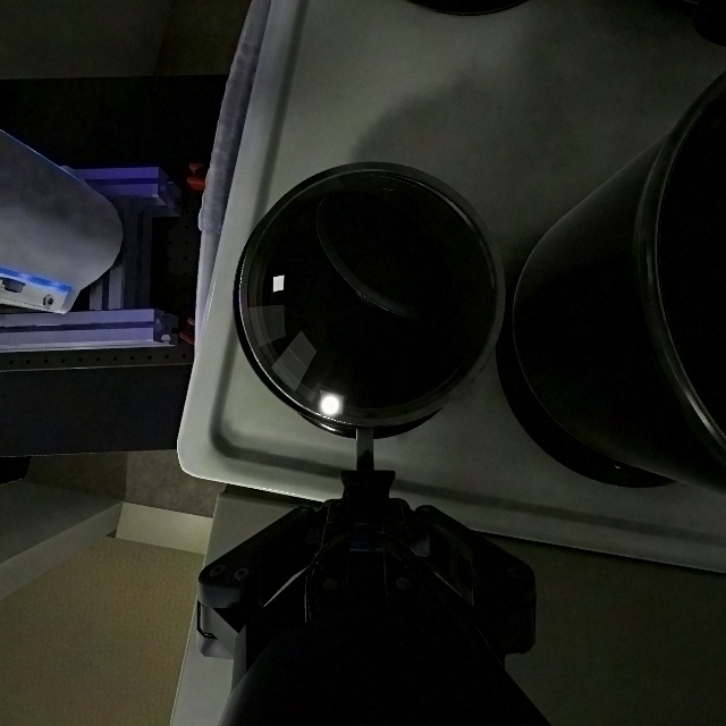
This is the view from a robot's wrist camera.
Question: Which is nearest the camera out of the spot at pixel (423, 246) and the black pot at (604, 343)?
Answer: the spot at pixel (423, 246)

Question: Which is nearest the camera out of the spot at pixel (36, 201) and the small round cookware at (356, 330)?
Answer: the small round cookware at (356, 330)

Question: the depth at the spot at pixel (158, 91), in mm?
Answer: approx. 421 millimetres

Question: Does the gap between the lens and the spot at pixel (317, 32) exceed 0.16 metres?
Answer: yes

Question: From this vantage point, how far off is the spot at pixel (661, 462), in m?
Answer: approx. 0.133 metres

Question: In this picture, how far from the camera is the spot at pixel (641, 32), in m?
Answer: approx. 0.243 metres

